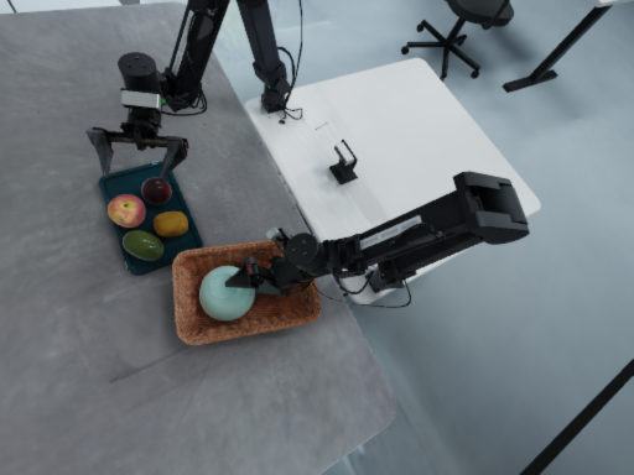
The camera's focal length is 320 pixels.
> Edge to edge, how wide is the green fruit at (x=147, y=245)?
Approx. 58mm.
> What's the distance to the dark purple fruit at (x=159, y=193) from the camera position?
Approx. 732mm.
